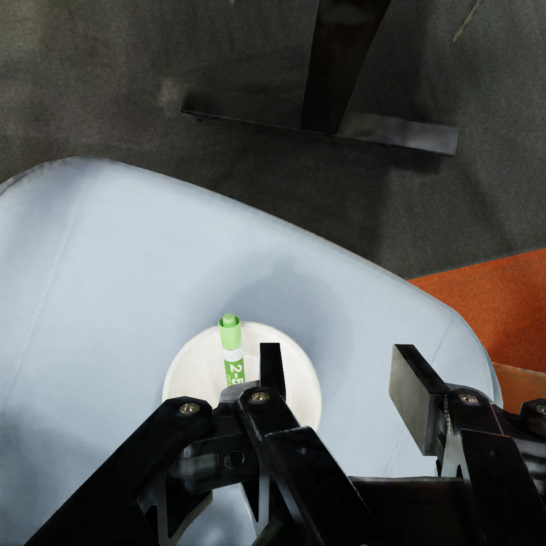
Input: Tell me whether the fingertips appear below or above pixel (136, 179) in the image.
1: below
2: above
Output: 1
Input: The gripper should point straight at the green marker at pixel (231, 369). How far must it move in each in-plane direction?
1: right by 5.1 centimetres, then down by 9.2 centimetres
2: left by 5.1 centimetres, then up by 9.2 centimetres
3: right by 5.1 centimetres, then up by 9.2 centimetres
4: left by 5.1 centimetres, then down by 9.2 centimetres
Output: 4
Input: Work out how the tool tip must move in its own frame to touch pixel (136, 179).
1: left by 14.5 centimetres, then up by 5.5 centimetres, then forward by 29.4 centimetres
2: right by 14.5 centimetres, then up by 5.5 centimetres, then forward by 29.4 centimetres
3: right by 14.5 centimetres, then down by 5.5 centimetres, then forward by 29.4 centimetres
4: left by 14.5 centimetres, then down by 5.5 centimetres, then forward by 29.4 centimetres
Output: 1
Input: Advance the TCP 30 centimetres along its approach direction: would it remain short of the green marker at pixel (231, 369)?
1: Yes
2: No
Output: 2
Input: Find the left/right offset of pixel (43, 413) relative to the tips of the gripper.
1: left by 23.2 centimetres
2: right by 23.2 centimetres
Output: 1
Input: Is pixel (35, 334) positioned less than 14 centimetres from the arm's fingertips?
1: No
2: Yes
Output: 1
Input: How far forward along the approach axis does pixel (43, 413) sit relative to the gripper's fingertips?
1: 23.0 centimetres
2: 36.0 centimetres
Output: 1
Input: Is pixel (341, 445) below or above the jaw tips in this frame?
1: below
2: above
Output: 1
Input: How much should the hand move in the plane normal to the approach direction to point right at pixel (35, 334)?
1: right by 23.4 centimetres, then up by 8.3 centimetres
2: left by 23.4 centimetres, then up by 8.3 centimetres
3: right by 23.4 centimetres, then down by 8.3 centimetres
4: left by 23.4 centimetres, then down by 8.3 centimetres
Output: 4
